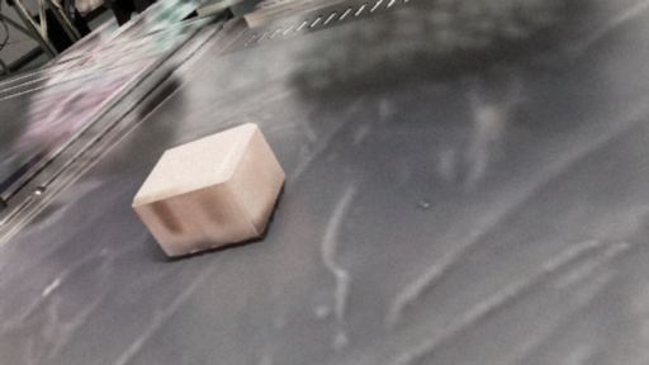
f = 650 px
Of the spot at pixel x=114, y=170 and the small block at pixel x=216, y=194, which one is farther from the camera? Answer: the spot at pixel x=114, y=170
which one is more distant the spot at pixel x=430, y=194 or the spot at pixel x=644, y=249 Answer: the spot at pixel x=430, y=194
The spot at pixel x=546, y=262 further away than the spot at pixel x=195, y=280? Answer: nope
